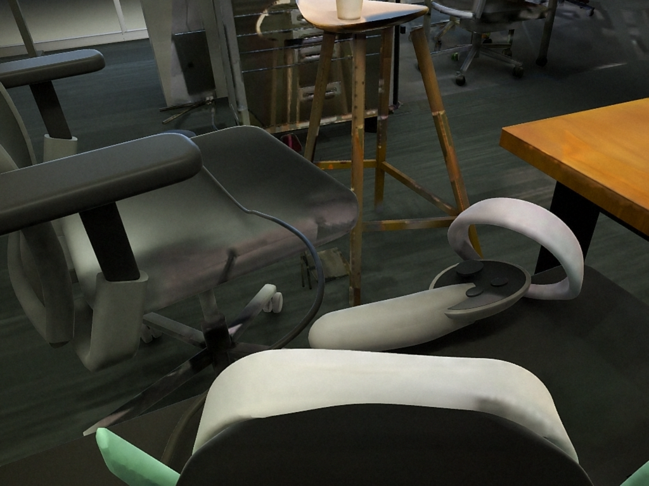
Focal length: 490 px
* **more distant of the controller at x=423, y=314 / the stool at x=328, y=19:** the stool
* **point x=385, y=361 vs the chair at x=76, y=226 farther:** the chair at x=76, y=226
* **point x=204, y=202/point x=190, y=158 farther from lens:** point x=204, y=202
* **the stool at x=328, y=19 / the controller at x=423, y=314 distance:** 117.0 centimeters
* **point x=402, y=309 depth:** 32.2 centimeters
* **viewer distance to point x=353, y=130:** 129.2 centimeters
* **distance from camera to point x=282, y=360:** 21.1 centimeters
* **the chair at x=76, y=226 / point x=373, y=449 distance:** 78.5 centimeters
